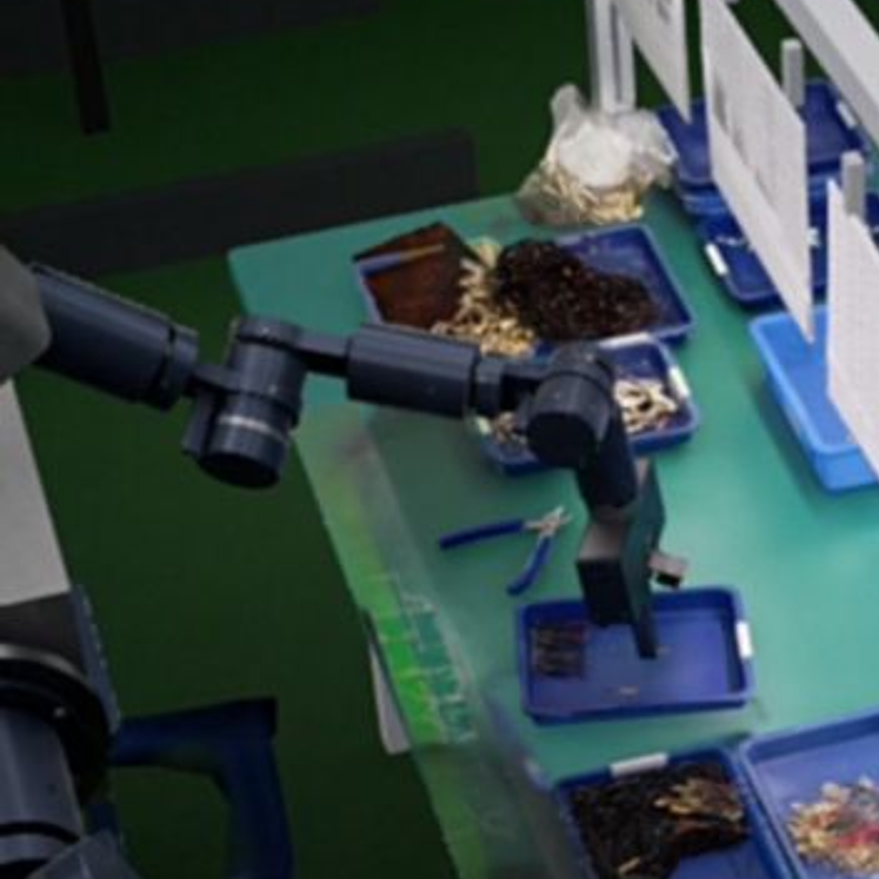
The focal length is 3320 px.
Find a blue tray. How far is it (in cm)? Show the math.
Position in the image: (707, 662)
Edges: (516, 665), (748, 645)
Size in the image = sqrt((748 - 516)^2 + (665 - 645)^2) = 233 px
Physical size ≈ 21.8 cm
Distance = focal length * physical size / size in the image = 3320 * 21.8 / 233 = 310.6 cm
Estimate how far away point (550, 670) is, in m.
3.119
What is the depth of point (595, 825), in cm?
292.7
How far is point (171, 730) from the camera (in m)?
3.575
